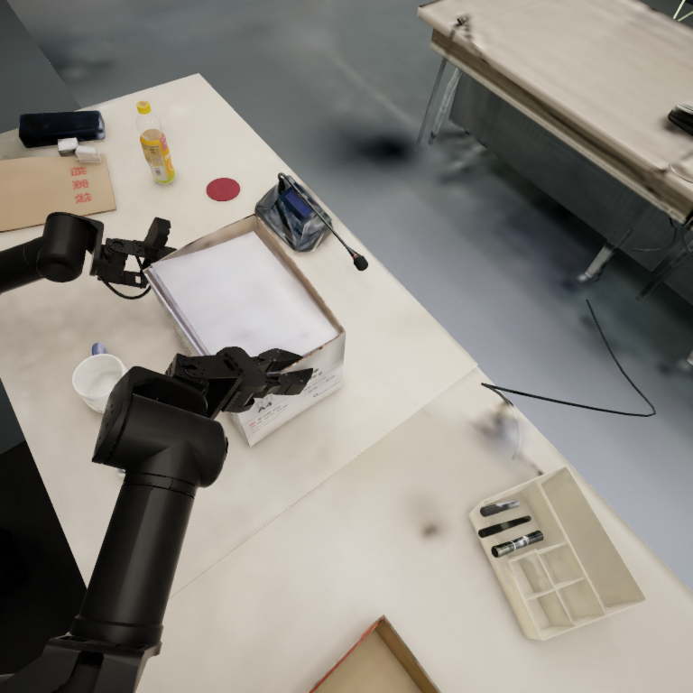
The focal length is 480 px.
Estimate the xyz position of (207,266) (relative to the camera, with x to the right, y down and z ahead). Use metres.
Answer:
(-0.260, -0.149, 0.904)

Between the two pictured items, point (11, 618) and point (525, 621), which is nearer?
point (525, 621)

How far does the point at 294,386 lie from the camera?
75.9 cm

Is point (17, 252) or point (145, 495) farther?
point (17, 252)

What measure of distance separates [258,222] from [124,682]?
0.780m

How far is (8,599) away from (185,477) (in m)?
1.052

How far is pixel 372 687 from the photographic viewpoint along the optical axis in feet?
2.498

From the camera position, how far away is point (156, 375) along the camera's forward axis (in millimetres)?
543

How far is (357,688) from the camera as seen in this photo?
29.89 inches

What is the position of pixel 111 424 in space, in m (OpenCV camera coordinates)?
(-0.230, 0.076, 0.473)

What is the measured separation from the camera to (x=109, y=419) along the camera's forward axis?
48.6 cm

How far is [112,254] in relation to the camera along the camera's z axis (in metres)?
0.941

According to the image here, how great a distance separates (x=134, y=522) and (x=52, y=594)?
0.987 m

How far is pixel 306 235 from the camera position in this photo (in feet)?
3.968

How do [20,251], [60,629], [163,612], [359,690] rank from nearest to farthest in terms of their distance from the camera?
1. [163,612]
2. [359,690]
3. [20,251]
4. [60,629]

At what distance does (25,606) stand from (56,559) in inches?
4.48

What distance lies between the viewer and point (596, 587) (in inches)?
33.41
